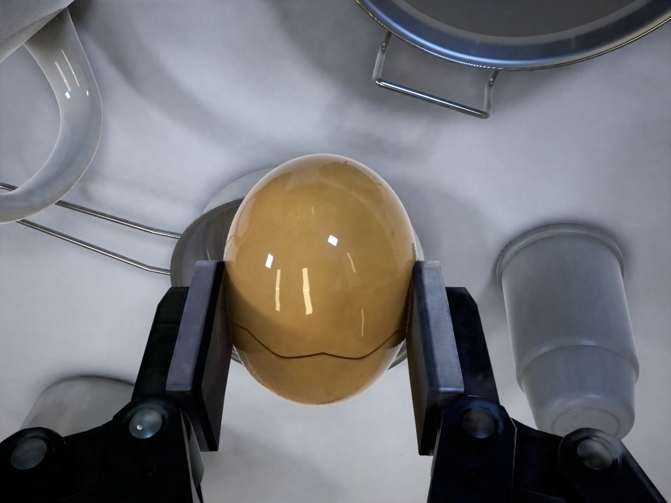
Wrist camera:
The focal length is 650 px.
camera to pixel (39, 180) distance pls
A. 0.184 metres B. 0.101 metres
A
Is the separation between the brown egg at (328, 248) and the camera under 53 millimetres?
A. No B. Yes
A
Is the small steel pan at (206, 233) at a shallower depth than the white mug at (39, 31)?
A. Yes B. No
B
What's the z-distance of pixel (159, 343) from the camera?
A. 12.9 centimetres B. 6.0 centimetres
A
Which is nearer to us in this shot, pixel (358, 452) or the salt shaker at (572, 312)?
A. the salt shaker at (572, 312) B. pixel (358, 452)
A
